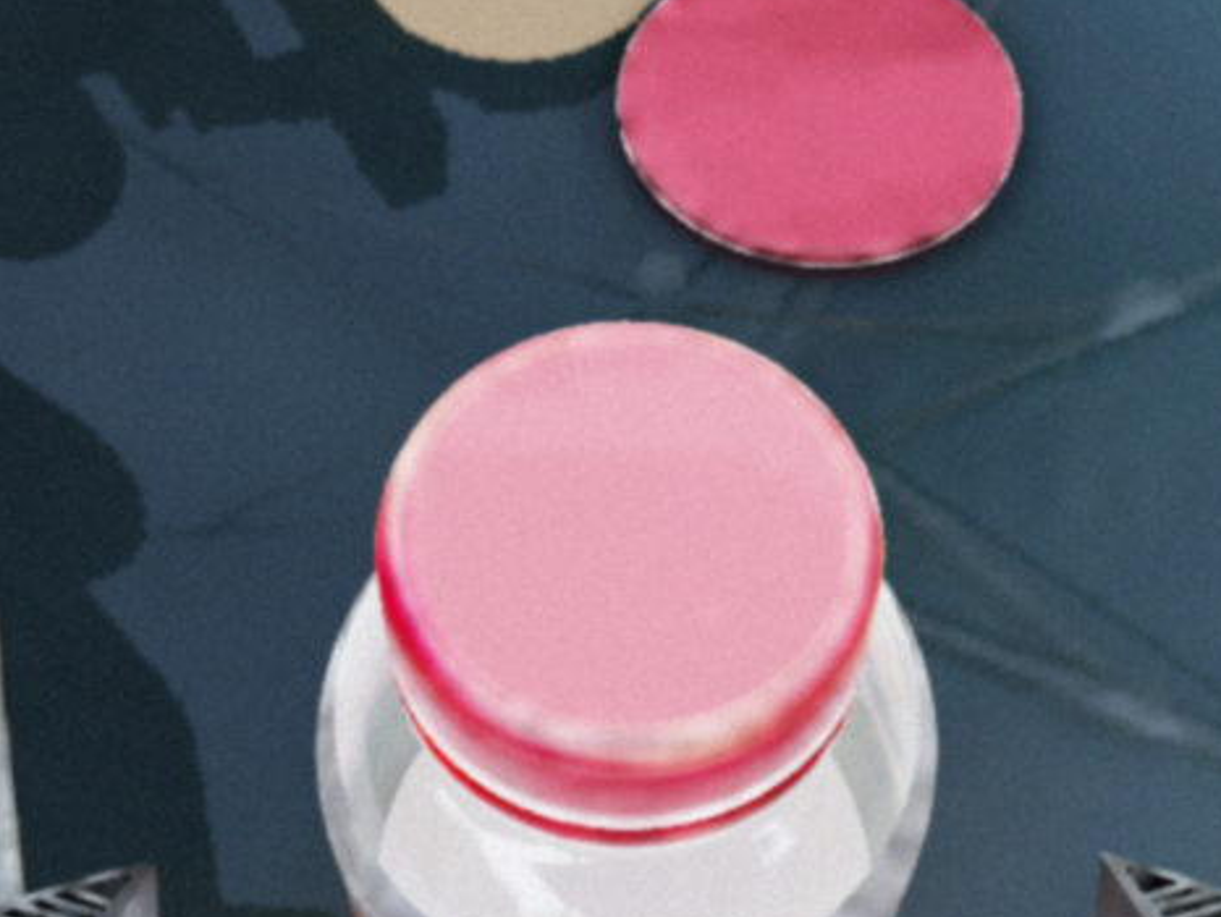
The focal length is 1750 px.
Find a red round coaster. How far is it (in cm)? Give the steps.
Pixel: (792, 142)
Edges: (619, 108), (1021, 108)
Apparent size = 1021 - 619 = 402 px
True size ≈ 8.7 cm
Depth = focal length · true size / apparent size = 1750 · 8.7 / 402 = 37.9 cm
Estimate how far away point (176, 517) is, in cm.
33.0
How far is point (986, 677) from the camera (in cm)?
31.6
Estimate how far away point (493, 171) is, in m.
0.37
